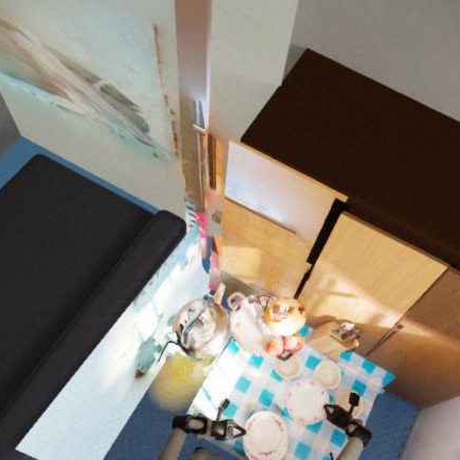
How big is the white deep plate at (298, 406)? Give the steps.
Physical span ≈ 17.6 cm
Opposite edges: (307, 378), (307, 424)
Span in the image = 424 − 378 = 46 px
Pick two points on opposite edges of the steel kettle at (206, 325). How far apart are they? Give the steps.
Physical span ≈ 23.8 cm
Opposite edges: (191, 300), (221, 350)
Span in the image = √((221 − 191)² + (350 − 300)²) = 58 px
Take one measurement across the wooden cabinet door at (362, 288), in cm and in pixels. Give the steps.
Physical span ≈ 33.6 cm
Opposite edges: (315, 264), (406, 311)
Span in the image = √((406 − 315)² + (311 − 264)²) = 102 px
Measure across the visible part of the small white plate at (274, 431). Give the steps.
Physical span ≈ 16.2 cm
Opposite edges: (244, 435), (287, 435)
Span in the image = 287 − 244 = 43 px
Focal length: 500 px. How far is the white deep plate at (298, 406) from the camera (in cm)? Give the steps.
Depth = focal length × physical span ÷ span in the image = 500 × 17.6 ÷ 46 = 191.3 cm
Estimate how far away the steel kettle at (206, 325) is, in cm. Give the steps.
Depth = focal length × physical span ÷ span in the image = 500 × 23.8 ÷ 58 = 205.2 cm
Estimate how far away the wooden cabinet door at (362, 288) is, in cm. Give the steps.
Depth = focal length × physical span ÷ span in the image = 500 × 33.6 ÷ 102 = 164.7 cm
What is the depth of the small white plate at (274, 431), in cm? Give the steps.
Depth = focal length × physical span ÷ span in the image = 500 × 16.2 ÷ 43 = 188.4 cm
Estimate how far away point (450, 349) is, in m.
1.687
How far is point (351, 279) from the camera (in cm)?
163.0
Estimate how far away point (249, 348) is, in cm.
200.6
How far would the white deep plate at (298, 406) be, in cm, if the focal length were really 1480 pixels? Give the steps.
Depth = focal length × physical span ÷ span in the image = 1480 × 17.6 ÷ 46 = 566.3 cm
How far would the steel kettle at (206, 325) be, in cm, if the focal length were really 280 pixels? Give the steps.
Depth = focal length × physical span ÷ span in the image = 280 × 23.8 ÷ 58 = 114.9 cm
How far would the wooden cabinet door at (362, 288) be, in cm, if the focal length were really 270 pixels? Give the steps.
Depth = focal length × physical span ÷ span in the image = 270 × 33.6 ÷ 102 = 88.9 cm
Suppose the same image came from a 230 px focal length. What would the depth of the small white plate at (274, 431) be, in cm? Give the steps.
Depth = focal length × physical span ÷ span in the image = 230 × 16.2 ÷ 43 = 86.7 cm
